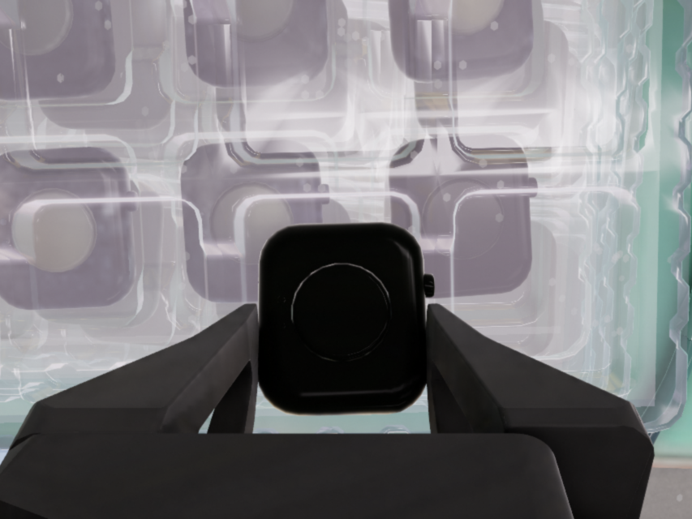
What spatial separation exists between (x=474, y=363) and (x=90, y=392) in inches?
2.30

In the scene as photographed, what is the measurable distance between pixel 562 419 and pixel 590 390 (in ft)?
0.04

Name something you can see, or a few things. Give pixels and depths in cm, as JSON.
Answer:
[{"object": "black watch case", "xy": [336, 358], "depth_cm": 17.9}]

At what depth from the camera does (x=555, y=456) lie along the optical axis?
0.349 ft

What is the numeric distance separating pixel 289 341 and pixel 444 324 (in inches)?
1.59

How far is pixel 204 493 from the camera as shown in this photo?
0.10 meters

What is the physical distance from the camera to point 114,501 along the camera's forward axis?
0.319ft

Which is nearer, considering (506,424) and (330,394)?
(506,424)

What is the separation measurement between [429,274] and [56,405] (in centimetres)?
10.0

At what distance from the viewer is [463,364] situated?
0.13 m

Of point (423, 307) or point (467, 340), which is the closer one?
point (467, 340)

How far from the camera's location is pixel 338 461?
0.329 feet

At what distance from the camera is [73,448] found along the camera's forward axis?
10.2 centimetres

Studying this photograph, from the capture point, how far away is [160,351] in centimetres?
13.7

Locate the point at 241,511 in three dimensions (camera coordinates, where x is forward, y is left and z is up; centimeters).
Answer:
(9.6, 1.2, -3.0)

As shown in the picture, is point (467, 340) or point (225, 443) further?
point (467, 340)

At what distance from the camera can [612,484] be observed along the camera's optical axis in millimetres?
109

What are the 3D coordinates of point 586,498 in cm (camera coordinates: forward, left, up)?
(11.0, -3.3, -3.3)
